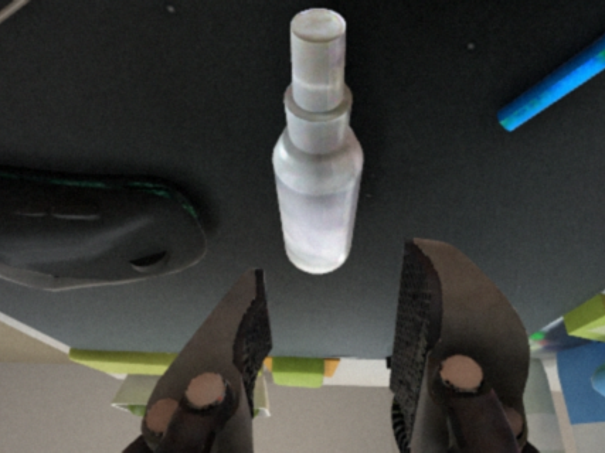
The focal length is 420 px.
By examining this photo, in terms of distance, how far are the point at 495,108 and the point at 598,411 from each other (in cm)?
36.2

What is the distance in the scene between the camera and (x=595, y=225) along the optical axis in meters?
0.201

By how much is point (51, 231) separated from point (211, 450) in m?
0.129

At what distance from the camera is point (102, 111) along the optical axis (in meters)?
0.149

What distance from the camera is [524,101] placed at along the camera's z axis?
0.129m

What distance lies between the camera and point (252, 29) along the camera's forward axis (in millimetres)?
119

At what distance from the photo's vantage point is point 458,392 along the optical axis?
73 millimetres

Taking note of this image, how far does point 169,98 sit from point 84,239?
0.228ft

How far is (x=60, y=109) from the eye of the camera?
15.0cm

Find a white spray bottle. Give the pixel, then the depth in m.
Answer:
[319,170], 0.129 m

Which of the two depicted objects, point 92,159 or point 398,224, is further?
point 398,224

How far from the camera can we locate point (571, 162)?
16.1 centimetres

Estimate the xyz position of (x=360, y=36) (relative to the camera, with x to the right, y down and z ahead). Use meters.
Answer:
(0.017, -0.054, 0.119)

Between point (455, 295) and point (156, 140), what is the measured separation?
0.409 feet

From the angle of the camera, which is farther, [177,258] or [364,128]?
[177,258]

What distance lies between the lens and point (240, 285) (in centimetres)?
11.7

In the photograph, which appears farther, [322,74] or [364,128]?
[364,128]

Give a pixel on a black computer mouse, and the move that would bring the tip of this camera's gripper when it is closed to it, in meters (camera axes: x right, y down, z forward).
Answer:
(23, 227), offset (-0.117, -0.015, 0.034)

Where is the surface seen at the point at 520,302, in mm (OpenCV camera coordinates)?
(155, 54, 293)
